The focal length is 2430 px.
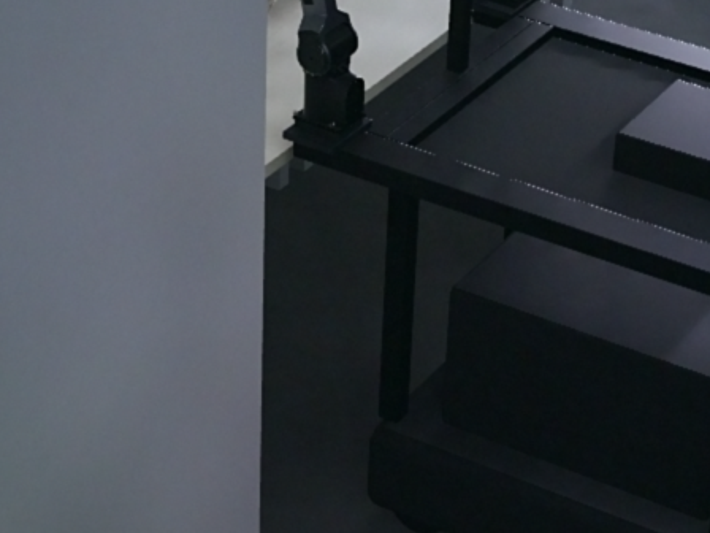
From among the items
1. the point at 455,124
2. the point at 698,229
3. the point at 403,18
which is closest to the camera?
the point at 698,229

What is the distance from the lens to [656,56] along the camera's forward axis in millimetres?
4209

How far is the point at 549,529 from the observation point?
4.09 metres

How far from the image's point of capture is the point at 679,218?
148.87 inches

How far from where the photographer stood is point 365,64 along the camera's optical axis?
164.75 inches

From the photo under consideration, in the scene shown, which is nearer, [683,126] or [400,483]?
[683,126]

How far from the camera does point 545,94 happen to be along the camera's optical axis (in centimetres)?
411.7

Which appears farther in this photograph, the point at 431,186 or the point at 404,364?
the point at 404,364

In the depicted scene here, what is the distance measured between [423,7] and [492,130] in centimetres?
46.5

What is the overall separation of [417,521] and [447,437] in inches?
6.56

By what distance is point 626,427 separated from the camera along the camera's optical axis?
401.6 centimetres

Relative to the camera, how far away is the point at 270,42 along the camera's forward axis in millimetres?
4244

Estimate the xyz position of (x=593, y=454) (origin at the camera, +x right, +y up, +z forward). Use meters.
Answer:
(0.401, -0.316, 4.081)

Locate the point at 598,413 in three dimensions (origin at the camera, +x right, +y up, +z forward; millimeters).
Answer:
(405, -244, 4035)

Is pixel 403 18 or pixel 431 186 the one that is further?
pixel 403 18

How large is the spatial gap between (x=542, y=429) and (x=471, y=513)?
7.70 inches

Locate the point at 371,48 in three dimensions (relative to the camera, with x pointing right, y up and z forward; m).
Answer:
(0.029, 0.381, 4.237)

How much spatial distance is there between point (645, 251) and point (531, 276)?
1.612 ft

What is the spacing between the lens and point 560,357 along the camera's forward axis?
402.5 cm

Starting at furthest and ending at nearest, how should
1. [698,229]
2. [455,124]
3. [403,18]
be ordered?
[403,18]
[455,124]
[698,229]

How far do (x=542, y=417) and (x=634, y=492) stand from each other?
198mm

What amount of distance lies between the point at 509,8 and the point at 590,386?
736mm

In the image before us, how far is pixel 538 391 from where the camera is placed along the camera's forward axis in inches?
160.76
